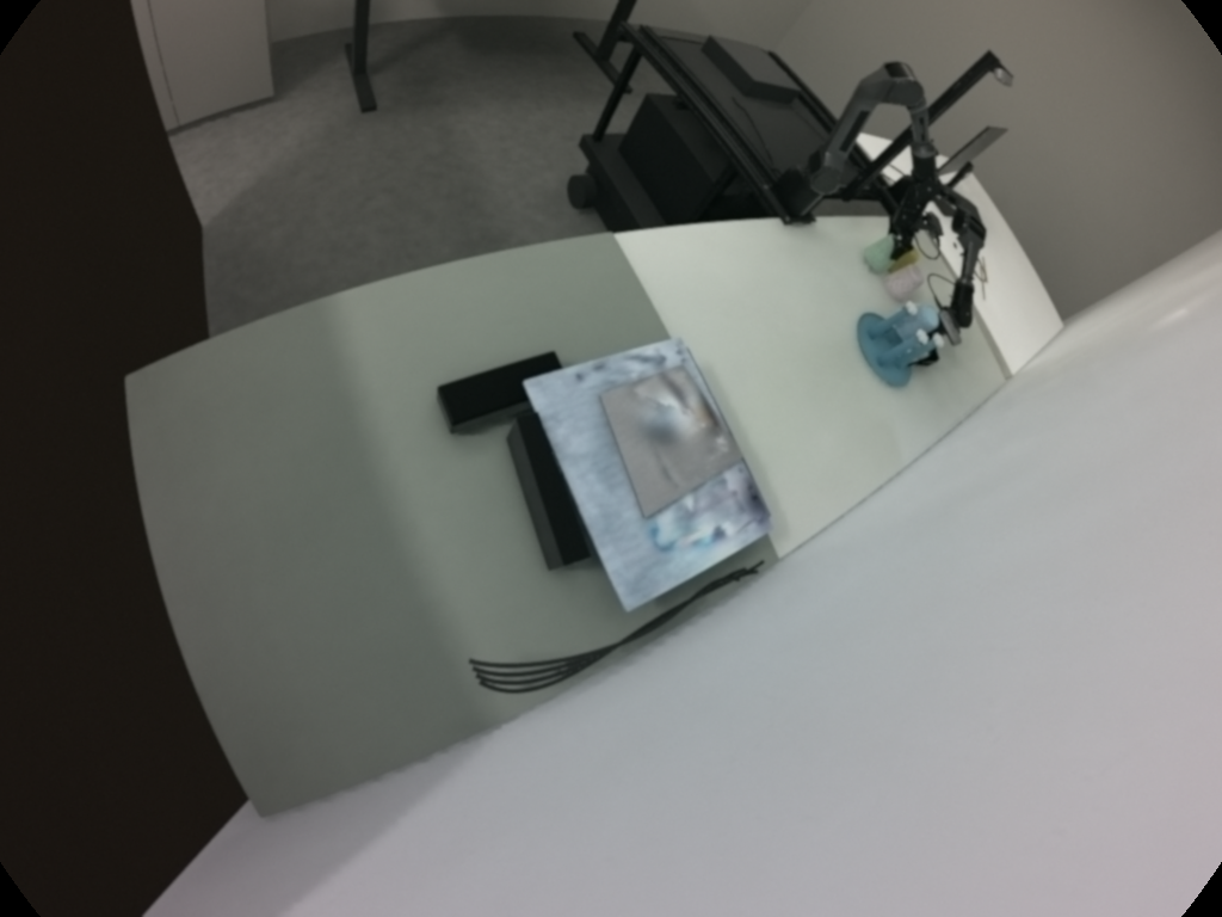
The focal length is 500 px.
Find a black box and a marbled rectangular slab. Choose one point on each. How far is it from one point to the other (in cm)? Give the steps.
Black box: at (494, 387), depth ≈ 60.8 cm
Marbled rectangular slab: at (623, 551), depth ≈ 56.9 cm
Gap across the image ≈ 25.0 cm
Depth gap = 60.8 − 56.9 = 3.9 cm
Total distance = √(gap across the image² + depth gap²) = √(25.0² + 3.9²) = 25.3 cm
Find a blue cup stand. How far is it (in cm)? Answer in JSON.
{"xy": [870, 331], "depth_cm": 98.0}
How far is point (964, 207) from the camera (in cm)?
98.3
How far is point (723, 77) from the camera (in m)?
1.205
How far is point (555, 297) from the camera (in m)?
0.722
